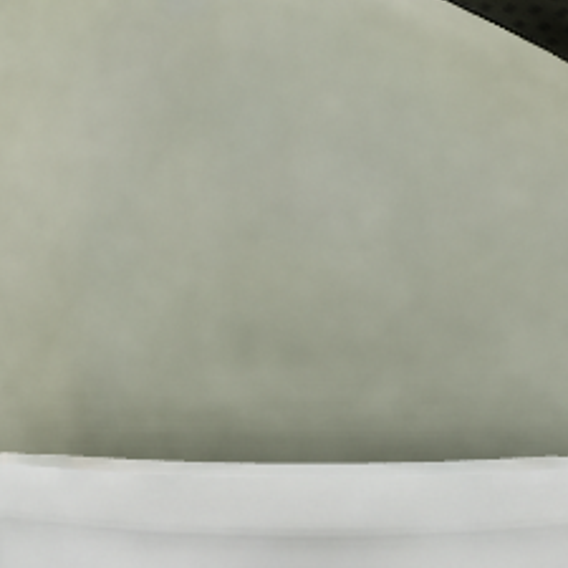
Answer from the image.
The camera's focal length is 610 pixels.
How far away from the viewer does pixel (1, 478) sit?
107 mm

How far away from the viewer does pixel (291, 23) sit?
123 mm

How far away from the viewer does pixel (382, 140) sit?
125 mm

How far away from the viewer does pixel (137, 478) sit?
105 mm

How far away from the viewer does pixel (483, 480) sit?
100 mm

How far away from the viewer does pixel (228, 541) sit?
109 mm

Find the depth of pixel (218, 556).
109 mm

